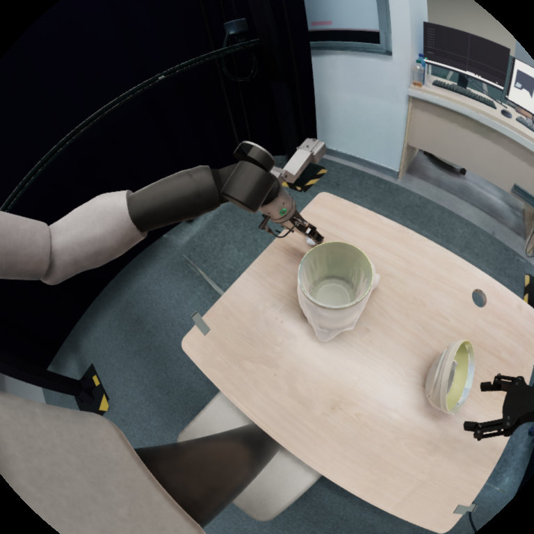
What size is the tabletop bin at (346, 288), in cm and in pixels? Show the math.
Physical size: about 15.7 cm
Opposite edges: (300, 305), (374, 265)
Size in pixels = sqrt((374 - 300)^2 + (305 - 265)^2) = 84 px
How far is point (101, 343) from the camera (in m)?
1.25
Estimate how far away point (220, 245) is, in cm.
146.2
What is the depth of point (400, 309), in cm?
44.5
